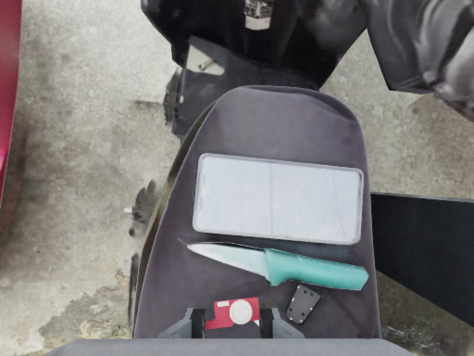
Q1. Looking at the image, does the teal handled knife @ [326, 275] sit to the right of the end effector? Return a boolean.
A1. True

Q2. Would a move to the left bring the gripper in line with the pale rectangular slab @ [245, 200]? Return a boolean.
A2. False

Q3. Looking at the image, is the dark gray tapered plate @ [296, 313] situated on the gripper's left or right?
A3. Right

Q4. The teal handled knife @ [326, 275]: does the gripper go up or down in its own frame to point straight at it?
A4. Up

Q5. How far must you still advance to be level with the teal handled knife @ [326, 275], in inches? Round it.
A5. 1 inch

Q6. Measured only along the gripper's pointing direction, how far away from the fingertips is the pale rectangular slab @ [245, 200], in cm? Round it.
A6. 3 centimetres

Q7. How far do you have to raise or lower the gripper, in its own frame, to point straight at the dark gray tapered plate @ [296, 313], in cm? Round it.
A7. 2 centimetres down

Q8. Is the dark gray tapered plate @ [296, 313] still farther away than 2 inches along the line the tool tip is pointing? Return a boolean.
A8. False

